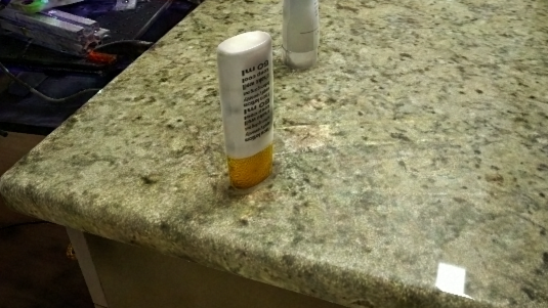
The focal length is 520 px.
> Quick one: depth of the white bottle at (241, 54) (metres)?
Depth: 0.325 m.
> Less than 0.9 m from the camera: is that where the spot at (399, 95) is?
Yes.
> In this picture, how far from the camera is the spot at (101, 189) (metres)?
I'd say 0.397 m.
> What distance is the spot at (545, 155) from the camera at (metres)?
0.424 m from the camera.
> What's the depth to the spot at (106, 281) (metres)?
Maybe 0.491 m.
> Given 0.9 m, is the spot at (36, 250) nearer the camera than that?
No.
> Which is the more faraway one, the spot at (504, 47) or the spot at (312, 252)?
It would be the spot at (504, 47).
> How far off is the spot at (504, 47) from the white bottle at (241, 54) (metres)?
About 0.371 m.
